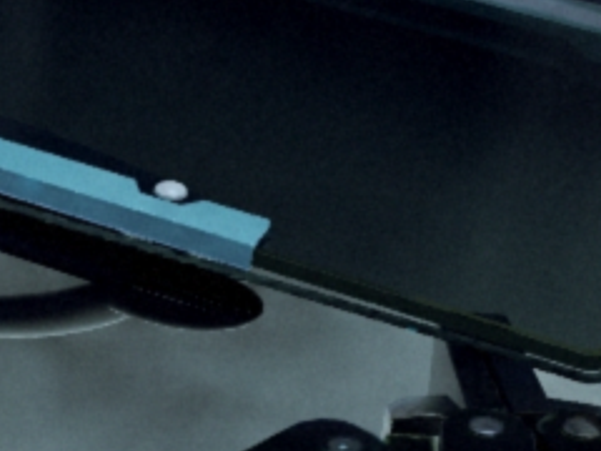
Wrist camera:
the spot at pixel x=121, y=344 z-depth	24.4 cm.
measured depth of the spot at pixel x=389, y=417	13.4 cm.
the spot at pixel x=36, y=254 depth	16.8 cm.
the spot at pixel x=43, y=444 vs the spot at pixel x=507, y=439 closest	The spot at pixel x=507, y=439.
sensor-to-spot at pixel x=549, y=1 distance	27.6 cm.
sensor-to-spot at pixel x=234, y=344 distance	24.5 cm.
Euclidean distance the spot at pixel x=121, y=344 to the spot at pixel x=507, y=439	14.0 cm.
